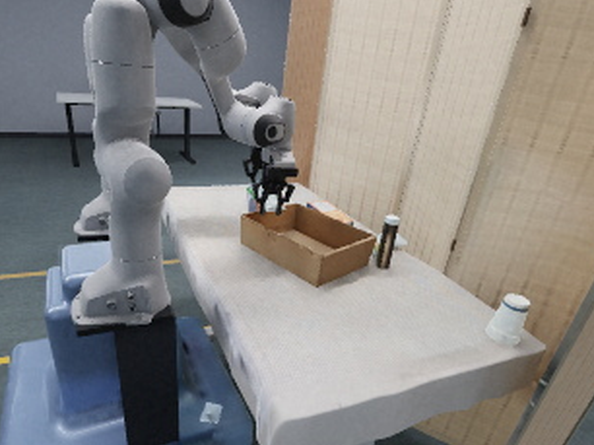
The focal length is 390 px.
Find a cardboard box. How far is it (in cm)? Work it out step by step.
Position in the image: (284, 243)
Edges: (240, 217), (361, 268)
Apparent span = sqrt((361 - 240)^2 + (268 - 217)^2) = 131 px
True span: about 42.5 cm
Distance = focal length * true span / apparent span = 390 * 42.5 / 131 = 126.5 cm
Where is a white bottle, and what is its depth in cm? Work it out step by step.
Position in the image: (509, 319)
Edges: (500, 341), (514, 307)
Apparent span = sqrt((514 - 500)^2 + (341 - 307)^2) = 37 px
True span: about 9.3 cm
Distance = focal length * true span / apparent span = 390 * 9.3 / 37 = 98.0 cm
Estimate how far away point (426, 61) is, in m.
1.483
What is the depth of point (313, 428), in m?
0.724
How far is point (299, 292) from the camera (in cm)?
108.5
